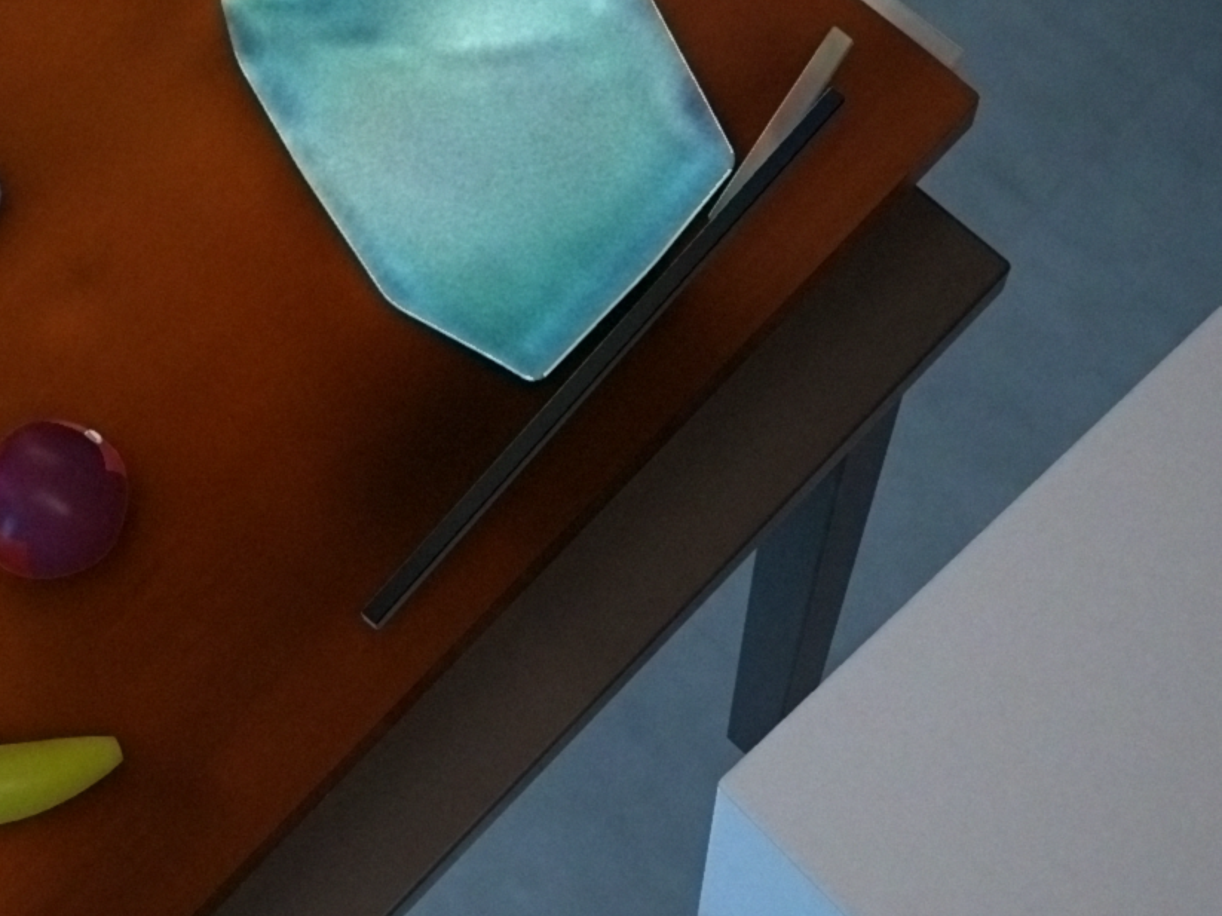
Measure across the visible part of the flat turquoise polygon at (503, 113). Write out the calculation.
Real size: about 11.5 cm
Endpoints: (329, 215), (663, 21)
Size in the image = sqrt((663 - 329)^2 + (215 - 21)^2) = 386 px
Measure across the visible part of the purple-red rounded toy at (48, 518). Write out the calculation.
Real size: about 4.4 cm
Endpoints: (48, 418), (48, 578)
Size in the image = 578 - 418 = 160 px
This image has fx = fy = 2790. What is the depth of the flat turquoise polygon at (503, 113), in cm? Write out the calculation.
Distance = focal length * real size / size in the image = 2790 * 11.5 / 386 = 83.1 cm
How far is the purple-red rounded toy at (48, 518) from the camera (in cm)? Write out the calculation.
Distance = focal length * real size / size in the image = 2790 * 4.4 / 160 = 76.7 cm
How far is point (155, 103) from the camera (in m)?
0.828
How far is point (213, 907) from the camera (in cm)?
77.1
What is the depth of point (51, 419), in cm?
77.2
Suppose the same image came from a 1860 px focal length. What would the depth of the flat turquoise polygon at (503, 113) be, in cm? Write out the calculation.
Distance = focal length * real size / size in the image = 1860 * 11.5 / 386 = 55.4 cm
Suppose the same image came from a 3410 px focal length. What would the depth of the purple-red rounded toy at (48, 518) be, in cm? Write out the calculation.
Distance = focal length * real size / size in the image = 3410 * 4.4 / 160 = 93.8 cm
